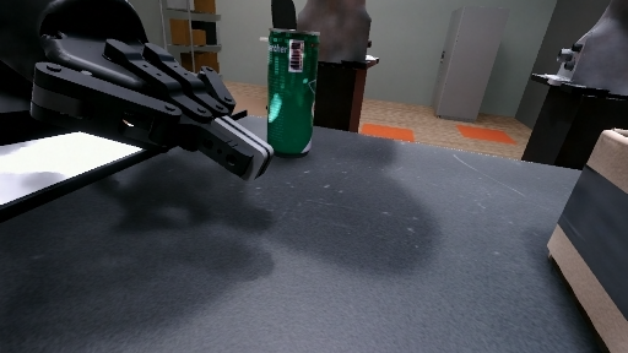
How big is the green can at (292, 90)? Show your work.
True span ≈ 12.9 cm
Endpoints: (290, 157), (294, 29)
Span in pixels = √((294 - 290)² + (157 - 29)²) = 128 px
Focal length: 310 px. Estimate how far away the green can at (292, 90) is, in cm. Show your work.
Depth = focal length × true span / span in pixels = 310 × 12.9 / 128 = 31.2 cm
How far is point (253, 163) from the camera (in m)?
0.175
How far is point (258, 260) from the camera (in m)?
0.193
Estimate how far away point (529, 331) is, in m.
0.160
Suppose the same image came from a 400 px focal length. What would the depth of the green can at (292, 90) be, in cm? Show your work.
Depth = focal length × true span / span in pixels = 400 × 12.9 / 128 = 40.3 cm
